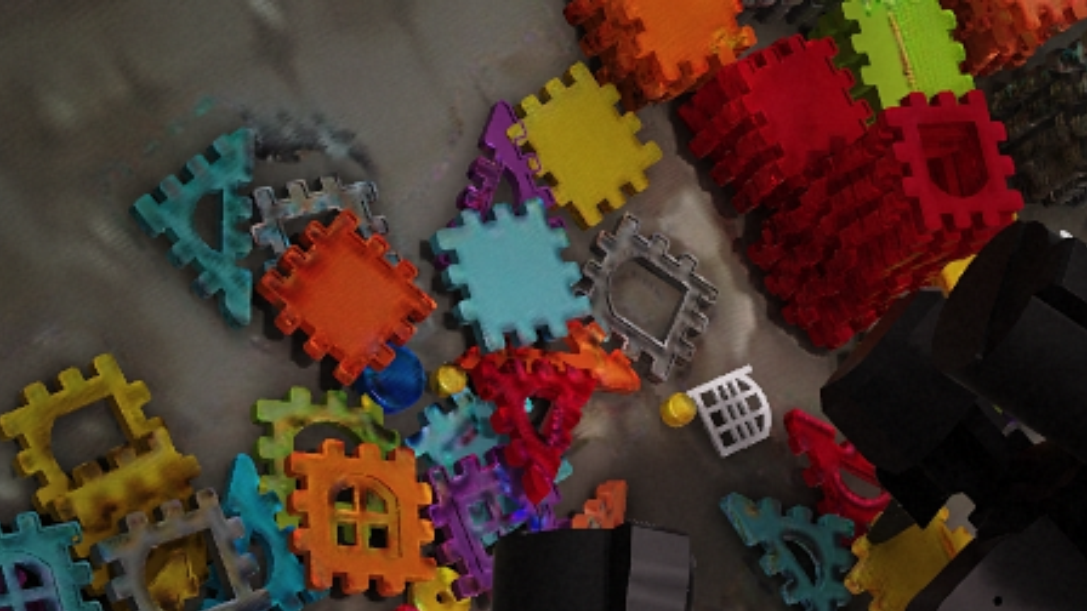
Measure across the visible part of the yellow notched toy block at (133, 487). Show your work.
Physical size ≈ 5.2 cm
Opposite edges: (69, 550), (174, 448)
Size in pixels = sqrt((174 - 69)^2 + (550 - 448)^2) = 146 px
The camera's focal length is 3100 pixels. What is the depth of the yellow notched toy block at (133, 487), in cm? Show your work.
Distance from the camera = focal length * physical size / size in pixels = 3100 * 5.2 / 146 = 110.4 cm
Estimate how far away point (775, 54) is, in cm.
119.8
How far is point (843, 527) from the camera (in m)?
1.201
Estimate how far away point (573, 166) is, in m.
1.180
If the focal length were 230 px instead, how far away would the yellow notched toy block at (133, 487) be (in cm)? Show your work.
Distance from the camera = focal length * physical size / size in pixels = 230 * 5.2 / 146 = 8.2 cm
